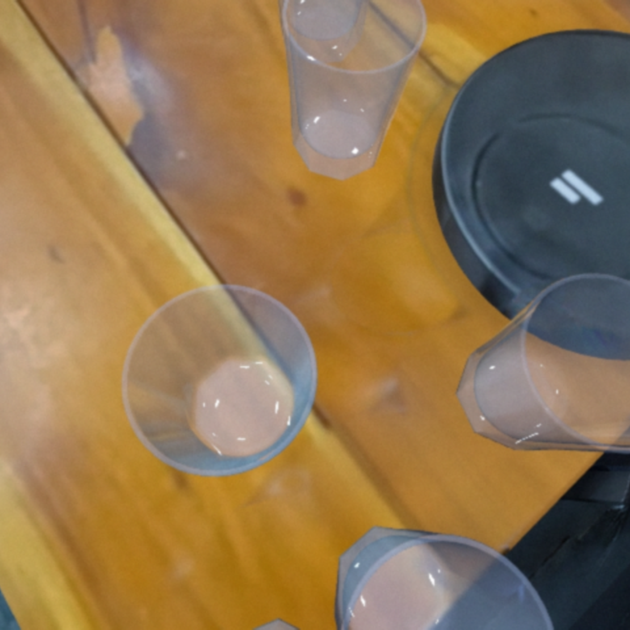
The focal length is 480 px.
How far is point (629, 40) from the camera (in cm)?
23.8
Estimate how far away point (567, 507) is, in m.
0.332
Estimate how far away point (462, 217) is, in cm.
19.8
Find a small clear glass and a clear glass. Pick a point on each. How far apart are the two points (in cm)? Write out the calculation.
Small clear glass: at (198, 418), depth ≈ 17.8 cm
Clear glass: at (609, 347), depth ≈ 16.3 cm
Gap across the image ≈ 14.6 cm
Depth gap = 17.8 − 16.3 = 1.5 cm
Straight-line distance = √(gap across the image² + depth gap²) = √(14.6² + 1.5²) = 14.7 cm
